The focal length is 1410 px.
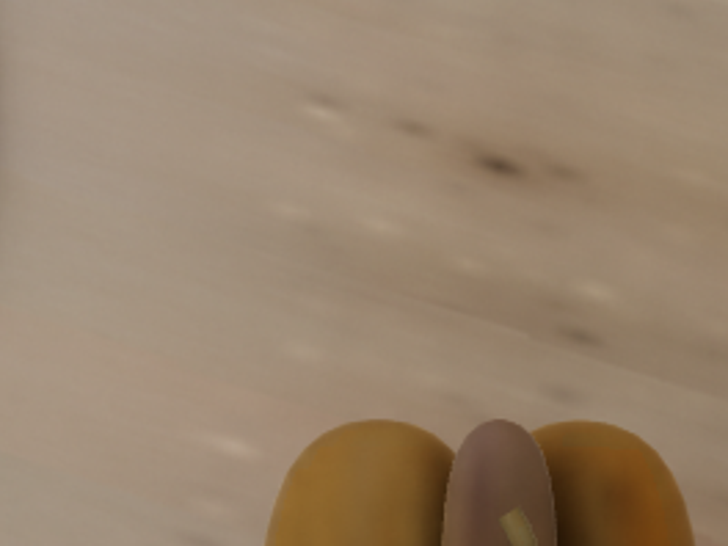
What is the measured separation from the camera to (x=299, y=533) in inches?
5.74

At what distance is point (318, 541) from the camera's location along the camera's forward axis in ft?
0.474

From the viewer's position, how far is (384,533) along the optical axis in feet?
0.471

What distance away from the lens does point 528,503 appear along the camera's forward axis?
13.7 cm

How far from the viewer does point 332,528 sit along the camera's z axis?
14.4cm
